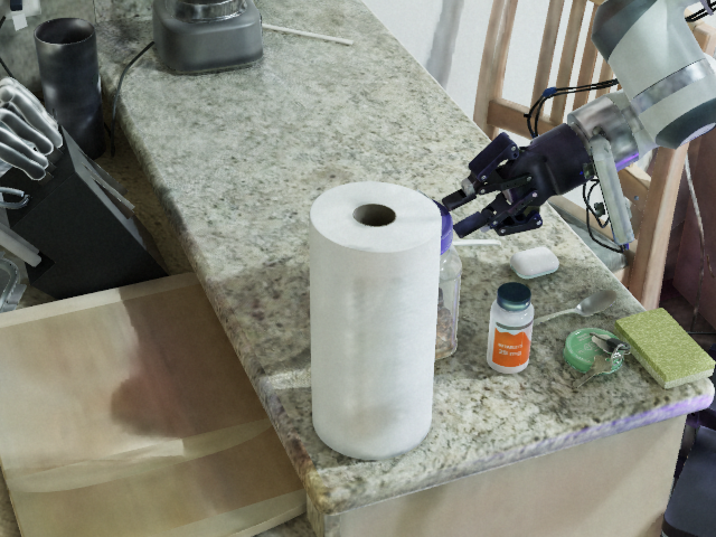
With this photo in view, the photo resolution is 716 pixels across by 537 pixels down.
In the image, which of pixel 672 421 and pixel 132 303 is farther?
pixel 132 303

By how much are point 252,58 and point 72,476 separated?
2.822 ft

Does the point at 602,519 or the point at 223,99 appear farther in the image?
the point at 223,99

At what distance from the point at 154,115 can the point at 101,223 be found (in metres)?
0.313

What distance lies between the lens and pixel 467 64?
106.72 inches

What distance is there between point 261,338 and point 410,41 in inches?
43.93

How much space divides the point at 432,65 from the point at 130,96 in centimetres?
74.8

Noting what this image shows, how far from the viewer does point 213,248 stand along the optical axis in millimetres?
1817

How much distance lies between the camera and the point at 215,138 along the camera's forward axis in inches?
80.50

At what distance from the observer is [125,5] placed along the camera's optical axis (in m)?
2.343

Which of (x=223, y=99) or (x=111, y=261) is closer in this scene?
(x=111, y=261)

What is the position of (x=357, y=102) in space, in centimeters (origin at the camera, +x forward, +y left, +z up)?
(213.7, 0.1, 26.0)

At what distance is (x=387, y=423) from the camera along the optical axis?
146.9 cm

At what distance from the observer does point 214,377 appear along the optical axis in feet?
5.737

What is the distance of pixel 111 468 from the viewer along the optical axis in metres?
1.616

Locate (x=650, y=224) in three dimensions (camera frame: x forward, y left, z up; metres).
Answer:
(2.383, -0.513, 0.077)

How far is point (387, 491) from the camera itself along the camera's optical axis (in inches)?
58.35
